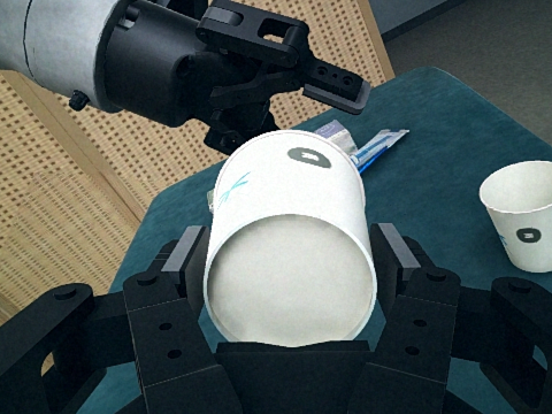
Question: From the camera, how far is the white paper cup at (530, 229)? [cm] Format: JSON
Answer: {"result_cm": 35.2}

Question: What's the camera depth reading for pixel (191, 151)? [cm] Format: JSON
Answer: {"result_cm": 135.3}

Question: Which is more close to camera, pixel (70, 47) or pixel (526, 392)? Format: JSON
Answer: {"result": "pixel (526, 392)"}

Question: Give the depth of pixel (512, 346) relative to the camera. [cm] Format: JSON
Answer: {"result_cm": 10.2}

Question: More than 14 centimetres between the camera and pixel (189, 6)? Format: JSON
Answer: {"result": true}

